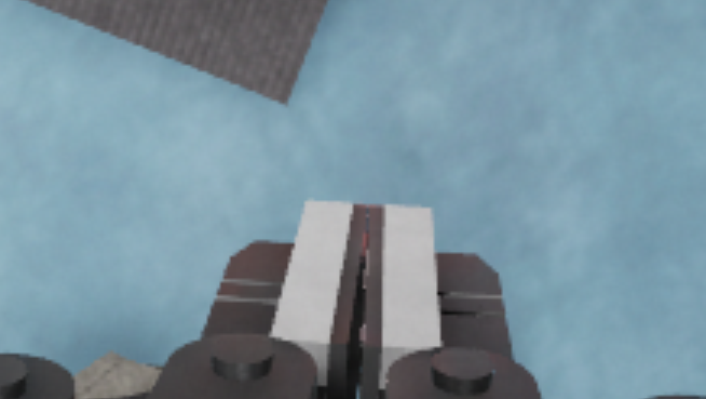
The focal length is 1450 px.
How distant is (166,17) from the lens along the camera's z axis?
0.21 m

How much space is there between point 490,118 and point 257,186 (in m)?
0.04

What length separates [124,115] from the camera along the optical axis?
0.703 ft

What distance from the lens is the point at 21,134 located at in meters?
0.21

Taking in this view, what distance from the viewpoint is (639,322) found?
234mm

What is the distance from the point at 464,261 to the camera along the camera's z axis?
5.95 inches

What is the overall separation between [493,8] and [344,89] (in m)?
0.03

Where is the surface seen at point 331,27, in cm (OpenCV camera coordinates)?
(-0.3, -2.6, 21.8)

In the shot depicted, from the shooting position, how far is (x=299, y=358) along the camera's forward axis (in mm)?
118

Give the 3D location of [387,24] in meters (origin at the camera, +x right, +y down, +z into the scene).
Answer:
(0.005, -0.027, 0.220)

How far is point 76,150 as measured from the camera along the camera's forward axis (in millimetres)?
214

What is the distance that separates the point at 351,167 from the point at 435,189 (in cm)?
1.4

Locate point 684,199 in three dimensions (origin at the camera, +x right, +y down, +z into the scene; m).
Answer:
(0.054, 0.000, 0.233)

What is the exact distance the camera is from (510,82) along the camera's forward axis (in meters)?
0.23

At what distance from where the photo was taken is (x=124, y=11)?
0.690 feet
